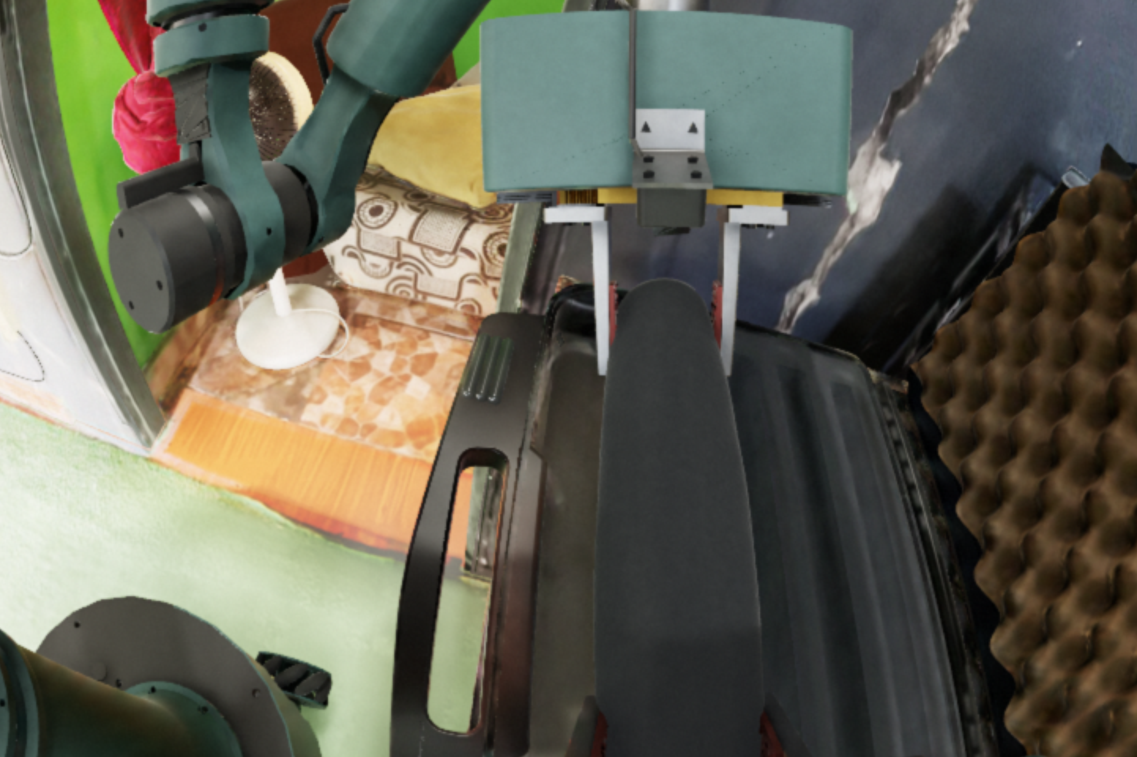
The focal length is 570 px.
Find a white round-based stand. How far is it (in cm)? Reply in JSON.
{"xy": [268, 333], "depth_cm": 115.6}
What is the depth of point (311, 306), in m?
1.247
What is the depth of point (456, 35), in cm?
21.4
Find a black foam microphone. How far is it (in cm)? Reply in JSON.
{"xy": [707, 598], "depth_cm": 15.8}
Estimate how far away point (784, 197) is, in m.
0.239
